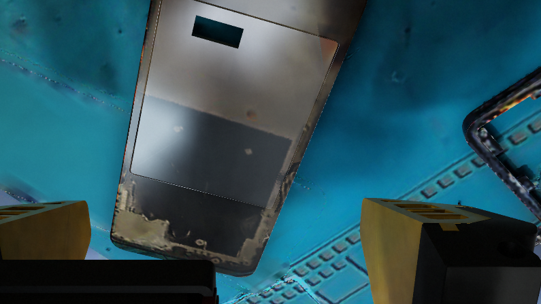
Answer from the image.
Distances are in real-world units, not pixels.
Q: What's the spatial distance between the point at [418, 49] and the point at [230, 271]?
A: 136 millimetres.
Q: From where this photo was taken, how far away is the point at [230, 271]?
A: 277 millimetres.
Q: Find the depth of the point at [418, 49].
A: 210 millimetres.
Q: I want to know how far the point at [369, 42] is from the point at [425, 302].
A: 107 millimetres.
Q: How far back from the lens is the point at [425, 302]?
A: 130 millimetres.
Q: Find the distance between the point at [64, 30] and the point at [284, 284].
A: 158 millimetres.
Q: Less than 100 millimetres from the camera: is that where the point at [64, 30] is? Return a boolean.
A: False
